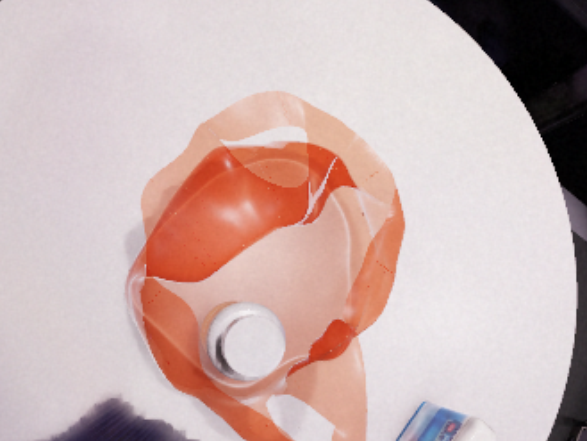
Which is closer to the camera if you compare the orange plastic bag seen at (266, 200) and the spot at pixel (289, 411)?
orange plastic bag seen at (266, 200)

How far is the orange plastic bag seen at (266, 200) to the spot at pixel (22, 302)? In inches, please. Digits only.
9.1

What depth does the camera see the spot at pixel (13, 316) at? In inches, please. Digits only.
10.9

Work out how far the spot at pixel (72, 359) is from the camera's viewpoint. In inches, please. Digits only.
11.2

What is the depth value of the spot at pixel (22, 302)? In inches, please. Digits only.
11.0

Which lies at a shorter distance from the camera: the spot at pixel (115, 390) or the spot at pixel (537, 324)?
spot at pixel (115, 390)

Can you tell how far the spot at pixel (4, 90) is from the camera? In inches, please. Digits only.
12.1

